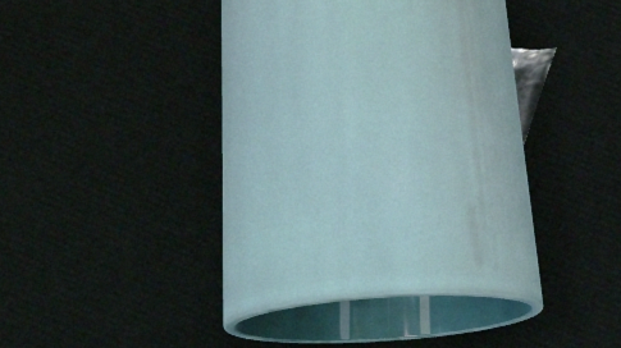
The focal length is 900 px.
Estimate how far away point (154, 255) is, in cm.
24.2
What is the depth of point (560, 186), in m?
0.24
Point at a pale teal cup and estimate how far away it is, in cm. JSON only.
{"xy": [342, 238], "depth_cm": 17.0}
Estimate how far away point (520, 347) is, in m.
0.23
